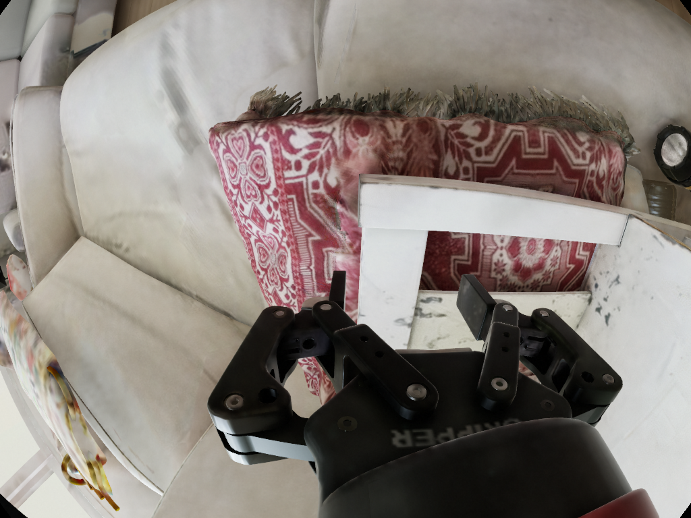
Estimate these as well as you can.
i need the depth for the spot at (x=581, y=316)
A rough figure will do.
Approximately 23 centimeters.
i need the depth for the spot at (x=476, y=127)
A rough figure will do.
Approximately 20 centimeters.
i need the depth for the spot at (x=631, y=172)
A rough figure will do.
Approximately 22 centimeters.
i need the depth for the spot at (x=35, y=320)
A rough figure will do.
Approximately 48 centimeters.
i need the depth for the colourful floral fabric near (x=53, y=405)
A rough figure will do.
Approximately 25 centimeters.
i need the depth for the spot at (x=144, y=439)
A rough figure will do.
Approximately 35 centimeters.
